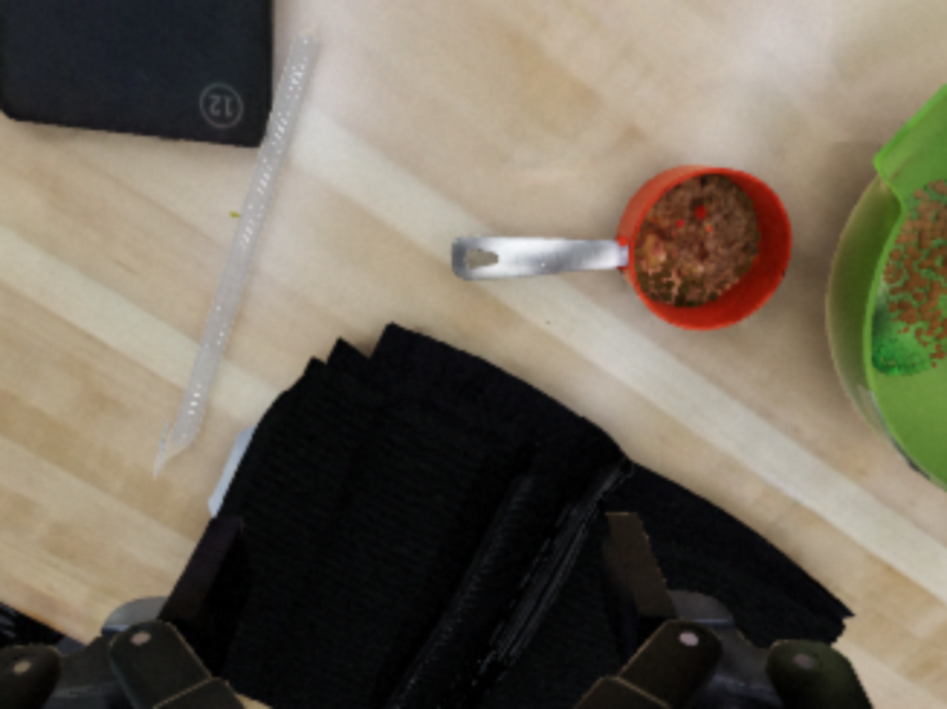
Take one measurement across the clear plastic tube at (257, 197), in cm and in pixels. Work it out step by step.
Real size ≈ 22.2 cm
Edges: (172, 456), (315, 24)
Apparent size = √((315 - 172)² + (456 - 24)²) = 455 px
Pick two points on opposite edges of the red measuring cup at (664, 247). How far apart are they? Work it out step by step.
Real size ≈ 15.5 cm
Edges: (451, 247), (790, 247)
Apparent size = 790 - 451 = 339 px
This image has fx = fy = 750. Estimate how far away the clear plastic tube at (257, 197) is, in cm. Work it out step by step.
Depth = focal length · real size / apparent size = 750 · 22.2 / 455 = 36.6 cm
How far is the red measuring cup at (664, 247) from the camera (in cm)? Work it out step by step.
Depth = focal length · real size / apparent size = 750 · 15.5 / 339 = 34.3 cm
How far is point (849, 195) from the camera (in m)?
0.365
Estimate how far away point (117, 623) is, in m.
0.146
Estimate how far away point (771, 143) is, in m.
0.356
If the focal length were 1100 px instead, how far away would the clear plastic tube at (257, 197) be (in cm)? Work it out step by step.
Depth = focal length · real size / apparent size = 1100 · 22.2 / 455 = 53.7 cm
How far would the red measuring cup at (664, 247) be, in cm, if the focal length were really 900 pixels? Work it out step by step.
Depth = focal length · real size / apparent size = 900 · 15.5 / 339 = 41.2 cm
